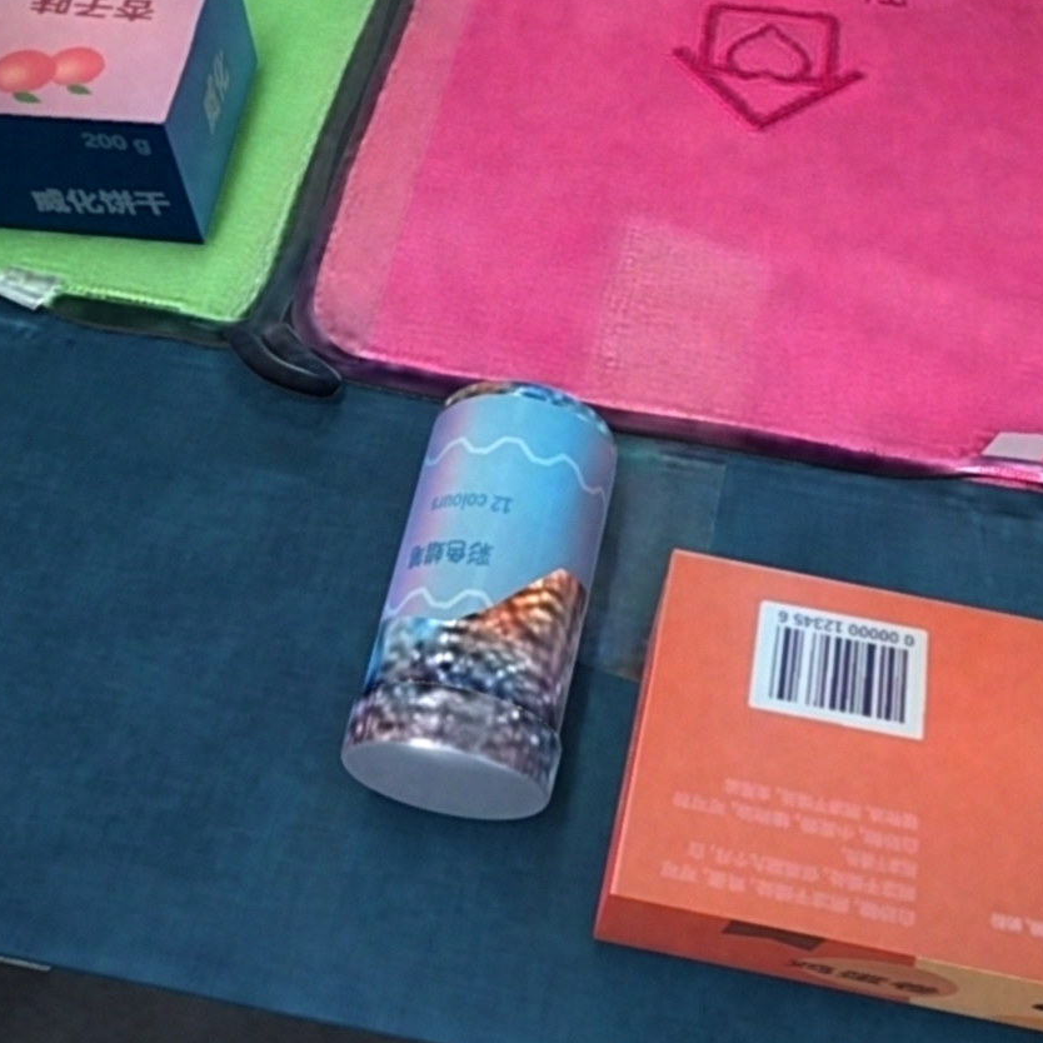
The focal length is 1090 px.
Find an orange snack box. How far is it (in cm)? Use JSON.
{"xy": [749, 831], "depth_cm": 24.0}
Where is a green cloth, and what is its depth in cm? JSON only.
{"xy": [280, 95], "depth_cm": 41.2}
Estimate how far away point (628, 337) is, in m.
0.363
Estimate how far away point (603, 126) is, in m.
0.408
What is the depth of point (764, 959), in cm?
26.0
